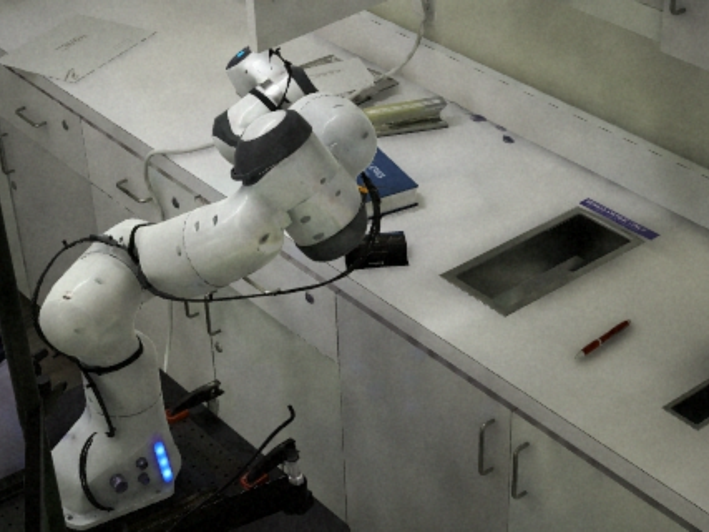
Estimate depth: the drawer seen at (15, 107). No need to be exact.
about 11 feet

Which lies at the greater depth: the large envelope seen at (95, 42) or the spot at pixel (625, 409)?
the large envelope seen at (95, 42)

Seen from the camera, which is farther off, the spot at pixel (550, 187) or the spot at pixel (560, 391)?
the spot at pixel (550, 187)

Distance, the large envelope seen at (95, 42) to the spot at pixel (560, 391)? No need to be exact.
about 5 feet

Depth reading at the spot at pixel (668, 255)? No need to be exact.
about 8 feet

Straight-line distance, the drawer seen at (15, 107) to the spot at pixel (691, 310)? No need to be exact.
about 6 feet

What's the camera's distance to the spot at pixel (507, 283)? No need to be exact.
about 9 feet

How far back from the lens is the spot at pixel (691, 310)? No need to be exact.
about 8 feet

